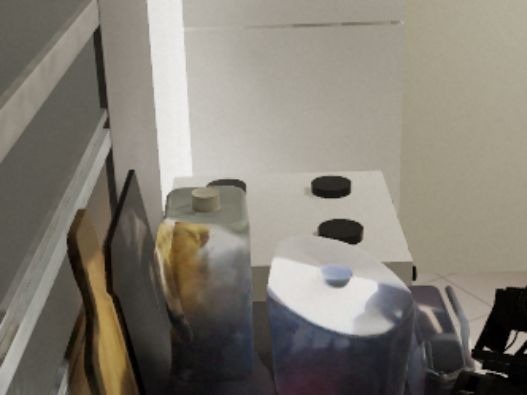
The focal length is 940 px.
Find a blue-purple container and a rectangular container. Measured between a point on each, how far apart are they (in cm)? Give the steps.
Blue-purple container: pixel (335, 340), depth ≈ 130.7 cm
Rectangular container: pixel (211, 275), depth ≈ 146.9 cm
Difference in the image plane ≈ 19.6 cm
Depth difference = 146.9 - 130.7 = 16.2 cm
Distance = √(difference in the image plane² + depth difference²) = √(19.6² + 16.2²) = 25.4 cm
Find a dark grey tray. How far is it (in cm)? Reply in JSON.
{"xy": [146, 327], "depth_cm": 146.1}
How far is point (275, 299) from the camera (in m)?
1.393
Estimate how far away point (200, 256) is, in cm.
145.6
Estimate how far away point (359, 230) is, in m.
2.057
